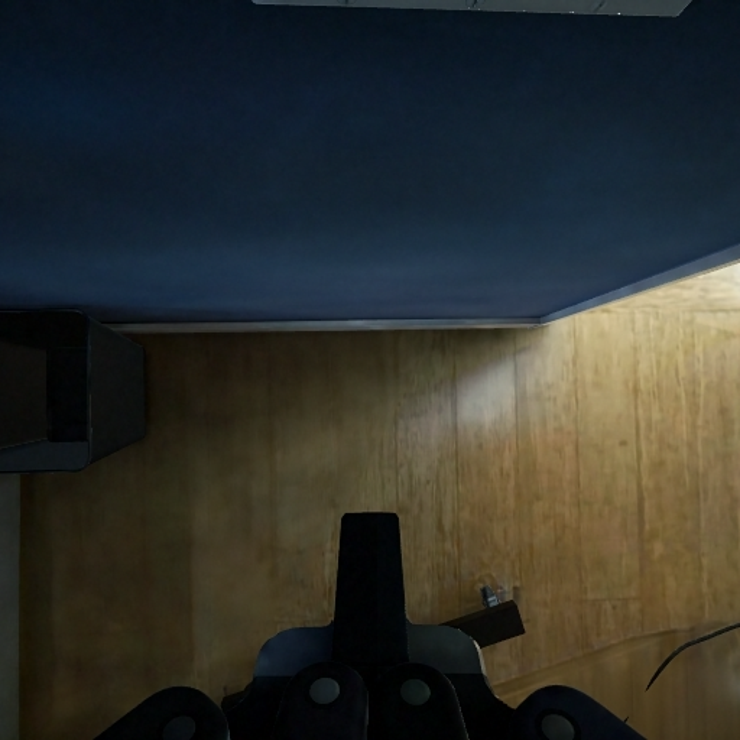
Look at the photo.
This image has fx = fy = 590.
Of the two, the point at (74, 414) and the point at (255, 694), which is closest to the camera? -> The point at (255, 694) is nearer the lens.
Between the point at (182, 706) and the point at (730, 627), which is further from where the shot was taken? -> Probably the point at (730, 627).
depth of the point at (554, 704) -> About 3.1 in from the camera.
